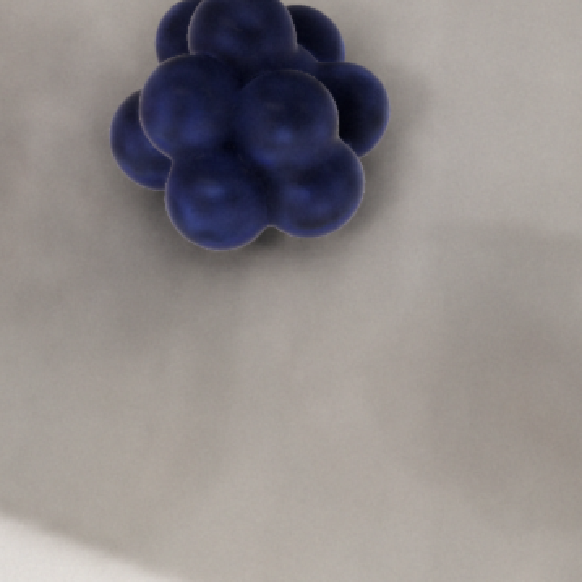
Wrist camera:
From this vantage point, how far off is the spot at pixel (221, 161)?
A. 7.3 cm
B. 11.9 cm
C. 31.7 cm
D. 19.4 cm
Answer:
D
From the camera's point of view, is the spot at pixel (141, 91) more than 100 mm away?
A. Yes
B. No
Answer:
A
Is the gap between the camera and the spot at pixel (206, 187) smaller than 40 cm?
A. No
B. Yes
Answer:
B
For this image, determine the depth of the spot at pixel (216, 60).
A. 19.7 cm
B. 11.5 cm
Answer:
A
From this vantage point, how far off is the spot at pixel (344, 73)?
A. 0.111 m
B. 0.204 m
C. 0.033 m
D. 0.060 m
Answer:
B
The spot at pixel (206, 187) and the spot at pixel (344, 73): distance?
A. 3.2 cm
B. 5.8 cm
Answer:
A
